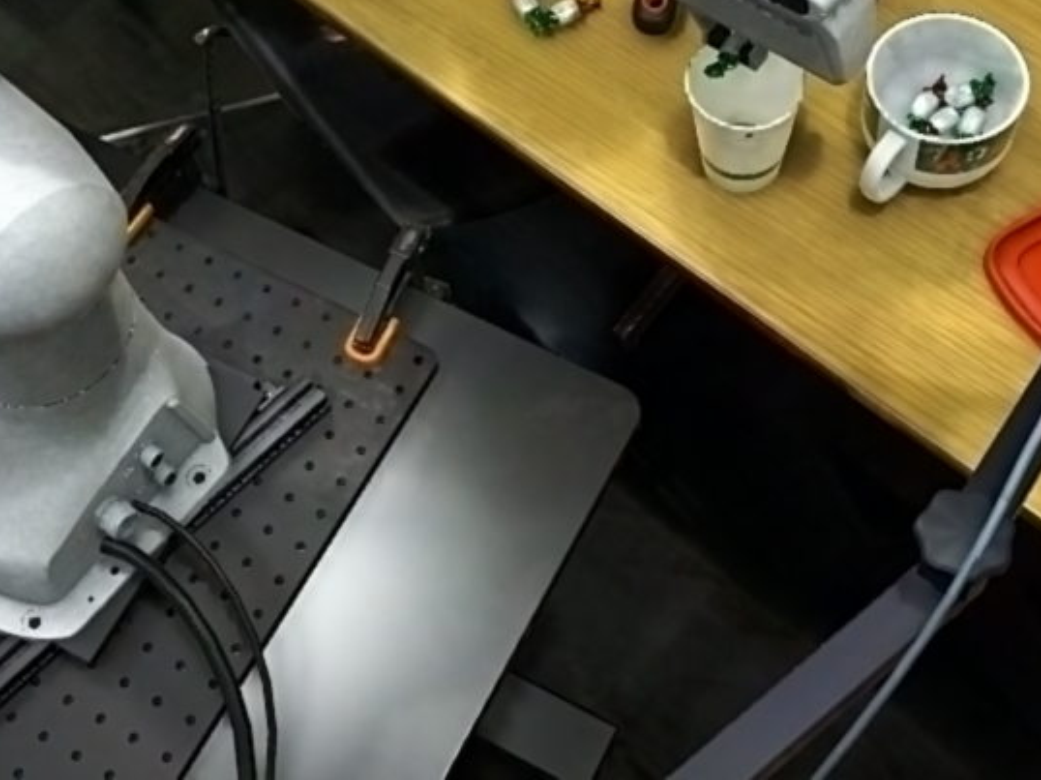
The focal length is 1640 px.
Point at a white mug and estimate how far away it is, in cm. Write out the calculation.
Location: (920, 41)
Endpoints: (942, 187), (947, 11)
Span in pixels = sqrt((947 - 942)^2 + (187 - 11)^2) = 176 px
True span ≈ 13.4 cm
Distance from the camera = focal length * true span / span in pixels = 1640 * 13.4 / 176 = 124.9 cm
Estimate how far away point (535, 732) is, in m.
1.708
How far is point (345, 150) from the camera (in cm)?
161.8
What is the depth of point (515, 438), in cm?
113.0
